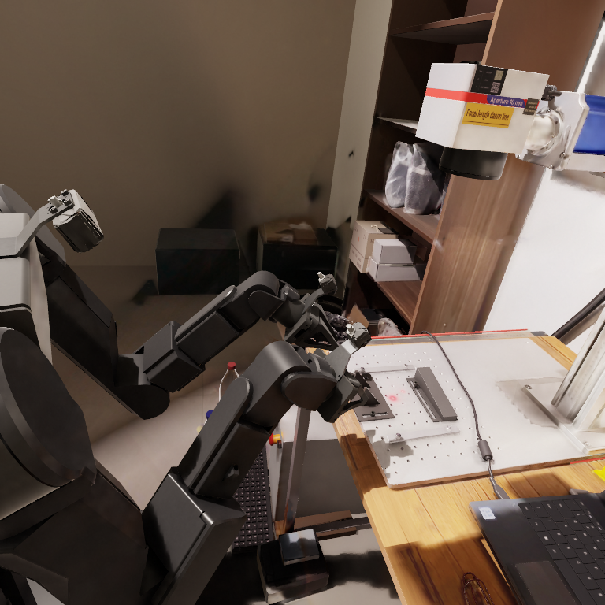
The camera sees the silver metal strip at (421, 433) at a depth of 70.6 centimetres.
Between the eyeglasses at (473, 592) and the perforated plate at (441, 465), the more distant from the lens is the perforated plate.
Of the black angle bracket at (431, 394) and the surface at (394, 569), the more remote from the camera is the black angle bracket at (431, 394).
The estimated depth of the black usb cable at (499, 493) from the camera is 62.0 centimetres.
Seen from the camera, the surface at (128, 536) lies at a depth of 38.6 centimetres.
The distance between the camera and the surface at (401, 479) comes out to 62.4 centimetres.
Measured point to point, the black usb cable at (499, 493) and the black angle bracket at (431, 394) are 20.4 centimetres apart.
